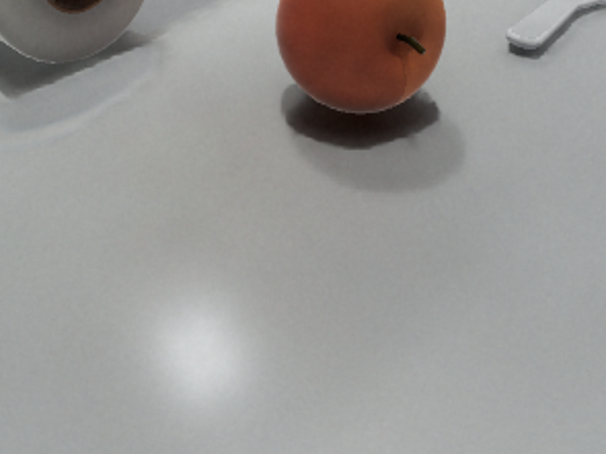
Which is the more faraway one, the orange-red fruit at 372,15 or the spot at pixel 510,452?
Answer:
orange-red fruit at 372,15
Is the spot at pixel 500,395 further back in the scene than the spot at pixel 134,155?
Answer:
no
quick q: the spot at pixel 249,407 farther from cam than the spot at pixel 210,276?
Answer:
no
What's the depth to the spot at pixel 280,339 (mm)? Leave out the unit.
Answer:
92
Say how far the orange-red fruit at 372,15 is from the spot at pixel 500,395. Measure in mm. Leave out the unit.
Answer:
86
